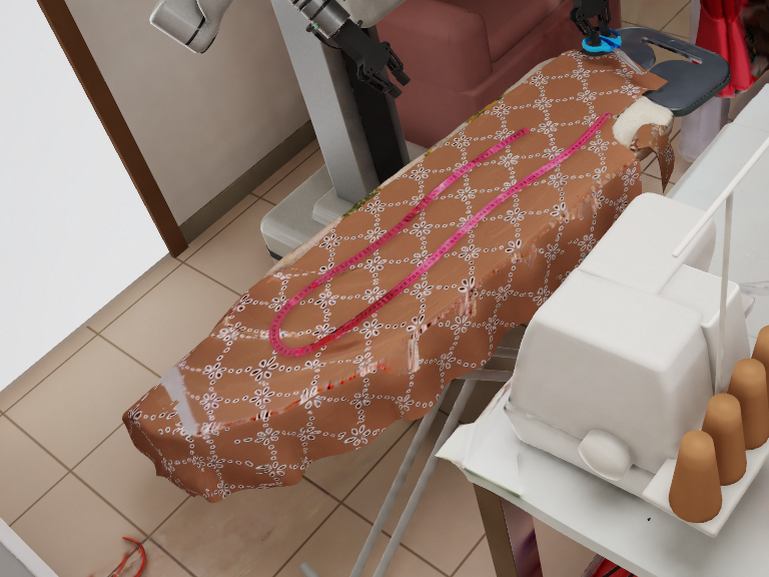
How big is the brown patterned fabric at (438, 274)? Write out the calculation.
Actual size ~ 95.3 cm
Edges: (168, 479), (616, 140)
Size in pixels = sqrt((616 - 168)**2 + (479 - 140)**2) = 562 px
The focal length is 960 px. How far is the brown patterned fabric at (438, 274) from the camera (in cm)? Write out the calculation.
Depth = focal length * actual size / size in pixels = 960 * 95.3 / 562 = 162.8 cm
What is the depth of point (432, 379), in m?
1.58
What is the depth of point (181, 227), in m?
3.07
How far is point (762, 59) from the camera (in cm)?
221.3
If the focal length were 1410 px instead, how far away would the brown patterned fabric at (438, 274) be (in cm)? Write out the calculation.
Depth = focal length * actual size / size in pixels = 1410 * 95.3 / 562 = 239.1 cm
